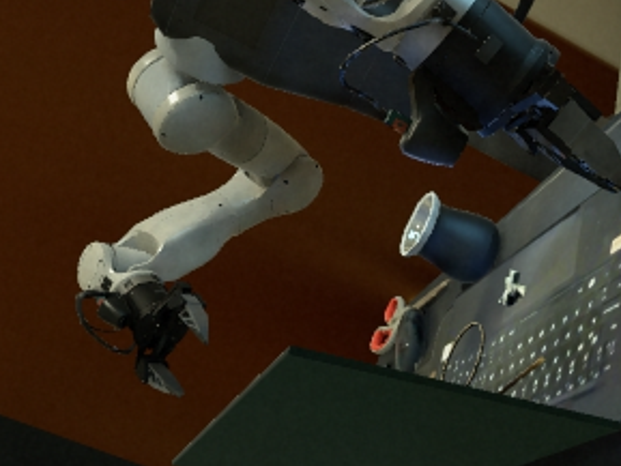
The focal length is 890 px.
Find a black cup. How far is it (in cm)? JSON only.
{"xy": [458, 233], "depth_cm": 102.9}
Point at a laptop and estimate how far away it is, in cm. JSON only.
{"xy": [594, 299], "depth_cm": 72.6}
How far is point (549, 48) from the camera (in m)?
0.599
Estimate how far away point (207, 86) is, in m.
1.198
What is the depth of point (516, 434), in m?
0.647
